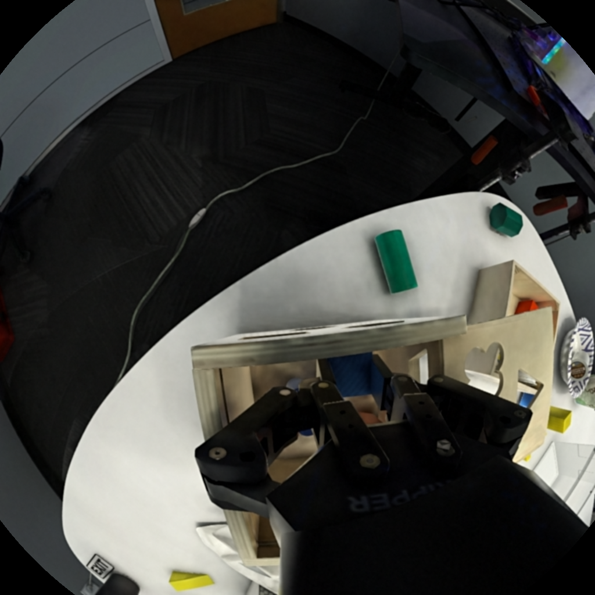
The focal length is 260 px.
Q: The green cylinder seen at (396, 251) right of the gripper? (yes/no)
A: yes
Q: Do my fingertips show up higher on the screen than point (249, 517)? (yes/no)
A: yes
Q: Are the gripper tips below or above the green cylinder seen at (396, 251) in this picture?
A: below
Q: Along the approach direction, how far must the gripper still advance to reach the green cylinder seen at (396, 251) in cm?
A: 8.5 cm
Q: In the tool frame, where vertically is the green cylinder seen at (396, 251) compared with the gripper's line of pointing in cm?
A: 8.0 cm up
